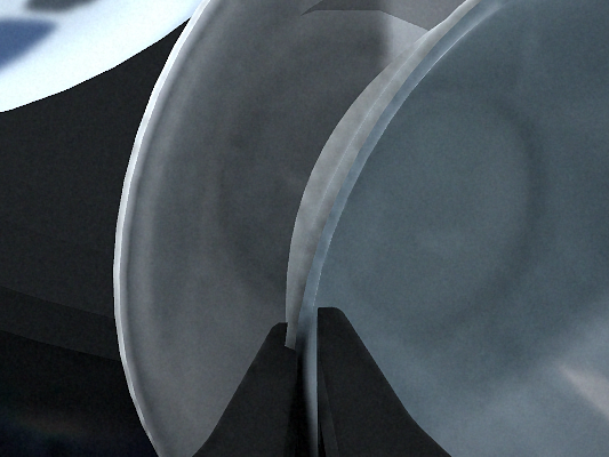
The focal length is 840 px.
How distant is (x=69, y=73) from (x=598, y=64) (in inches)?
3.64

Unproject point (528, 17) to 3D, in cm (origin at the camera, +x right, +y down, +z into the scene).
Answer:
(3.6, -3.4, 13.5)

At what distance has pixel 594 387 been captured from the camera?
169 millimetres

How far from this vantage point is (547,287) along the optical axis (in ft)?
0.58

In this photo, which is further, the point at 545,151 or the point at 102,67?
the point at 545,151

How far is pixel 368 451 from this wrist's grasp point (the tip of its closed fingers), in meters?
0.04

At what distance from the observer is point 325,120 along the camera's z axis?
0.613ft

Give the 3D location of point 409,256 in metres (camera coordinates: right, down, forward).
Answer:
(0.020, 0.005, 0.164)

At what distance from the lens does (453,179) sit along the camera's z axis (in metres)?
0.16

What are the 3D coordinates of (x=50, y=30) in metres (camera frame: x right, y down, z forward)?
(-0.037, -0.029, 0.122)

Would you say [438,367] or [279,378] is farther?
[438,367]

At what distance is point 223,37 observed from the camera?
0.443 ft

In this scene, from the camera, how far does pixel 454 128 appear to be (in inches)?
6.25

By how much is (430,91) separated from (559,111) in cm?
2.9

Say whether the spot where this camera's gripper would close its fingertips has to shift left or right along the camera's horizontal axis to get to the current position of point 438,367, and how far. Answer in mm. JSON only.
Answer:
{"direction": "right", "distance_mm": 27}

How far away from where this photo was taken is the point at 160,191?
13.8 cm

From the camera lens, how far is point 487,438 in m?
0.16

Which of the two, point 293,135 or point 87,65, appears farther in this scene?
point 293,135

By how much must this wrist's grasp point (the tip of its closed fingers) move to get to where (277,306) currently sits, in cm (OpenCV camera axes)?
(-0.7, 0.1, 7.5)

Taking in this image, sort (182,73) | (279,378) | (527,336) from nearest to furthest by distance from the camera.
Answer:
(279,378)
(182,73)
(527,336)

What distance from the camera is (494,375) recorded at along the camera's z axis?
0.564ft

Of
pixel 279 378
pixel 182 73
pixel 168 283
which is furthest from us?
pixel 168 283

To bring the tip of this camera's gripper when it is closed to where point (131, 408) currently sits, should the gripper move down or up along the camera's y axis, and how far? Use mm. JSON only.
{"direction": "down", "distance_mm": 22}

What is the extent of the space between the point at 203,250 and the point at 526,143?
6.9 centimetres

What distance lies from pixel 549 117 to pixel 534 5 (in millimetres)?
40

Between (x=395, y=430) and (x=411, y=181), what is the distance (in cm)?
8.6
